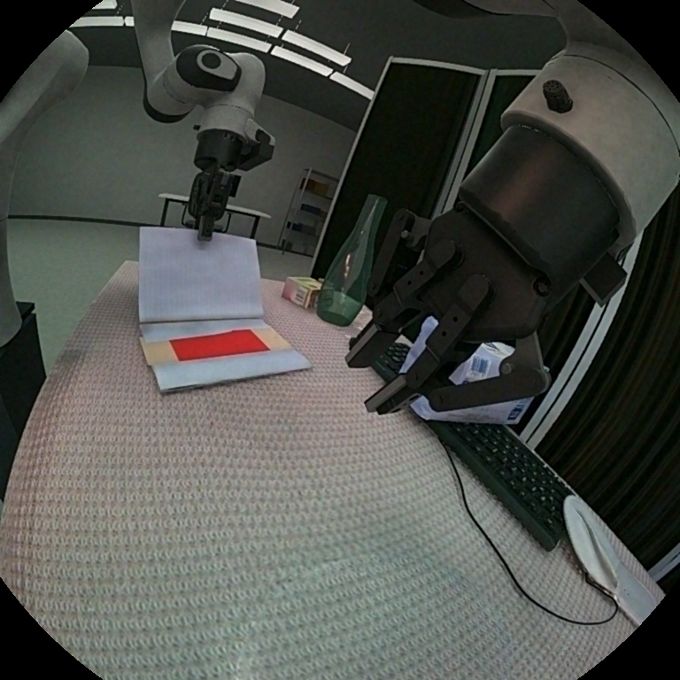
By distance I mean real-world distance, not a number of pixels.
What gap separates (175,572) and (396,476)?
21.3 centimetres

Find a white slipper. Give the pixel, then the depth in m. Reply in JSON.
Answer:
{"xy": [581, 540], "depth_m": 0.183}

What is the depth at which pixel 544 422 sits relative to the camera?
0.573m

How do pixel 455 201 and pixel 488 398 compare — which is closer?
pixel 488 398

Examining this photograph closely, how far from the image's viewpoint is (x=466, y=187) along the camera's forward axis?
0.343 feet

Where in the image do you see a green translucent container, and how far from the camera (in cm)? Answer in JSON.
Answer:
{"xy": [354, 265], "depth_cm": 53.3}

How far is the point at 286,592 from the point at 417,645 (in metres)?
0.097

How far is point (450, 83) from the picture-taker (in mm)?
713

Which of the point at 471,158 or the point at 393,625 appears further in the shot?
the point at 471,158

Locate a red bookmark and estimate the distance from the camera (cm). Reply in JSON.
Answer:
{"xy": [184, 350], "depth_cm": 31.5}

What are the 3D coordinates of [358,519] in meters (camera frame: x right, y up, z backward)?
(0.015, -0.145, -0.200)

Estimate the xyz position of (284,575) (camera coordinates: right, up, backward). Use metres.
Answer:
(-0.036, -0.153, -0.139)

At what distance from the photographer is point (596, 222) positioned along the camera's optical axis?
7.1 cm

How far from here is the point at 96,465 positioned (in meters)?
0.146

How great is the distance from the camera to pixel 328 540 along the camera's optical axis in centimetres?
17.5

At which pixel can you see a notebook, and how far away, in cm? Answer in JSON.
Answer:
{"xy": [213, 286], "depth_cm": 40.8}

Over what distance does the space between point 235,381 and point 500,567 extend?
34.0 centimetres

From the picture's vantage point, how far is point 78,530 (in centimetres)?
9.7

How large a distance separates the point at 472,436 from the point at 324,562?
10.33 inches

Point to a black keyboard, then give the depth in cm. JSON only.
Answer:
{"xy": [529, 498], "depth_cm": 24.4}

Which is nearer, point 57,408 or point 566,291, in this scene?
point 566,291

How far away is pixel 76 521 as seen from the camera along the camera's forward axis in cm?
10.1
